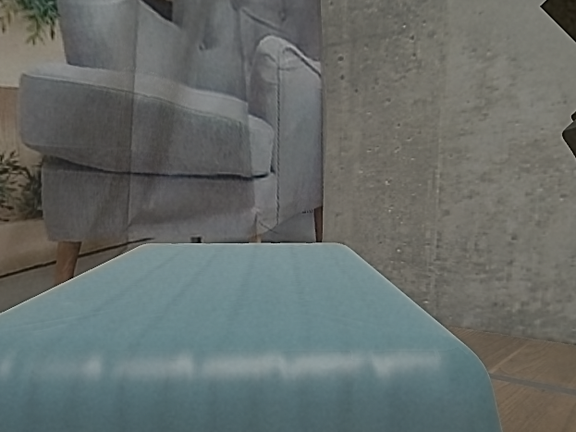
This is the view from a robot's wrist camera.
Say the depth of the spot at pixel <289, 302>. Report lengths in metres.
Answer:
About 0.082 metres.
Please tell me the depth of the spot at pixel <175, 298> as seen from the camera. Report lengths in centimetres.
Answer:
It's about 8.4 centimetres away.
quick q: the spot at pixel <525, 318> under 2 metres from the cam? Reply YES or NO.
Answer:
YES
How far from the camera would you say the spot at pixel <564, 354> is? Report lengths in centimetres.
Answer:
Roughly 76.4 centimetres.
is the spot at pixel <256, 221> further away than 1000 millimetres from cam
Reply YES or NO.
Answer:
NO
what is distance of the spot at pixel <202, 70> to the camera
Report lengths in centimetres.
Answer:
It's roughly 75.9 centimetres from the lens.
